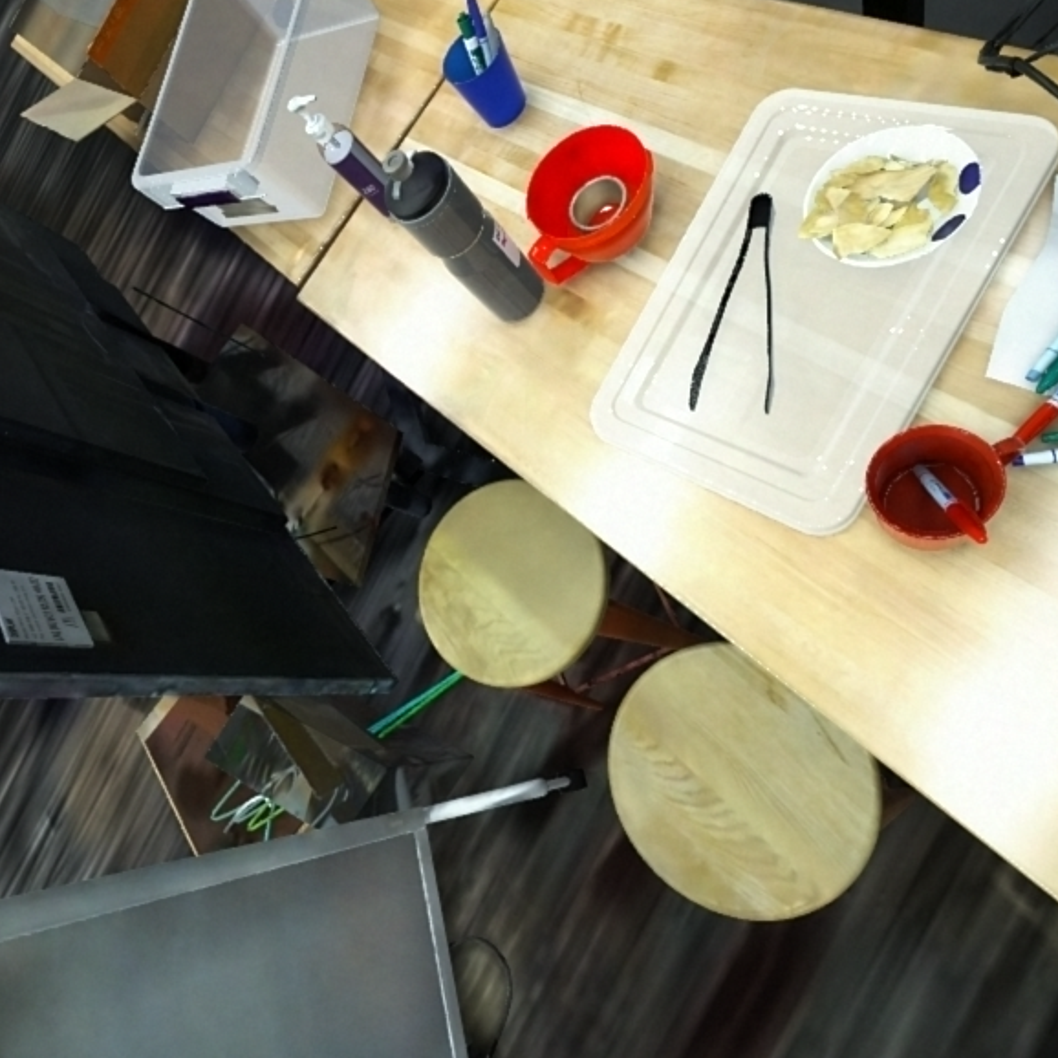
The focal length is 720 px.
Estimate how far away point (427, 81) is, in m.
1.054
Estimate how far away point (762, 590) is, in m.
0.657
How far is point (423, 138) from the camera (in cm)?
102.7
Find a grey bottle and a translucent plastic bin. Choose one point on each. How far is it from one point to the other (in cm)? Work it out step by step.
Grey bottle: at (467, 229), depth ≈ 70.7 cm
Translucent plastic bin: at (255, 19), depth ≈ 122.1 cm
Gap in the image plane ≈ 64.7 cm
Depth gap = 122.1 − 70.7 = 51.4 cm
Total distance = √(gap in the image plane² + depth gap²) = √(64.7² + 51.4²) = 82.6 cm
